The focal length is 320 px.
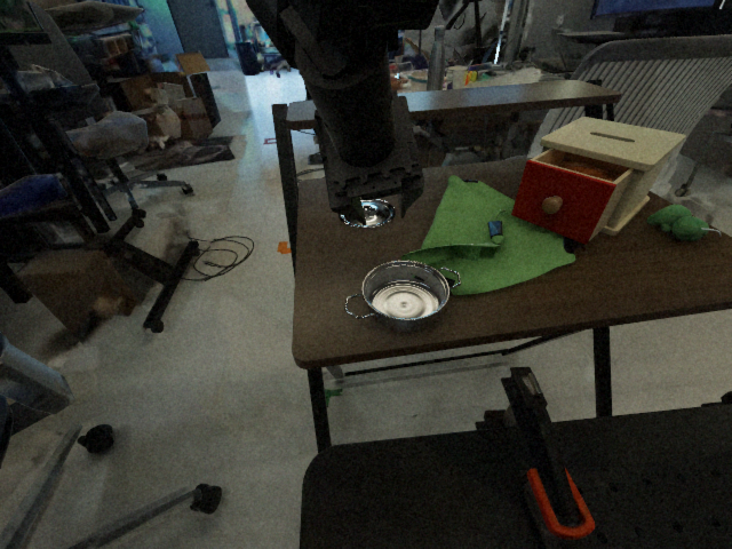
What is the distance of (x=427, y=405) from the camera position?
1030mm

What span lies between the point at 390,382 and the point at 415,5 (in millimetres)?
1045

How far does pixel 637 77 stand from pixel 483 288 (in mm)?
797

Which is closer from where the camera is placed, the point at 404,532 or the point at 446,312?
the point at 404,532

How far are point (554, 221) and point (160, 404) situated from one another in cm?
122.9

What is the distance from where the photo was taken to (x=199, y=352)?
3.986 ft

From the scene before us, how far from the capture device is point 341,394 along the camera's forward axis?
1.070 m

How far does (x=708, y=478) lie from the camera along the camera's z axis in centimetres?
22.8

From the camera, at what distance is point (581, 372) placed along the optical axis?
1.095 metres

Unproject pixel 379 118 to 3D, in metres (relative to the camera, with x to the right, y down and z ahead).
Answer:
(0.009, -0.112, 0.232)

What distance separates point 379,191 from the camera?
294 millimetres

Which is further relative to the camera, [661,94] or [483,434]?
[661,94]

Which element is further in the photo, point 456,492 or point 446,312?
point 446,312

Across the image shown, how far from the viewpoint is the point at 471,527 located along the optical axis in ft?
0.724

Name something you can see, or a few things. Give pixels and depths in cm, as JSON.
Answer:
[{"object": "wooden box", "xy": [578, 217], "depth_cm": 44.5}, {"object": "silver pot", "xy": [412, 301], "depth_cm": 39.6}, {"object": "green toy", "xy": [667, 217], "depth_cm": 47.7}]

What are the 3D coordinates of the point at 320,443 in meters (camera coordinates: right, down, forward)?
(-0.099, 0.369, 0.710)

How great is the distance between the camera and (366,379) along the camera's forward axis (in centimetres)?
110.7

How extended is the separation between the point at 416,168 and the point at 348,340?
7.52 inches
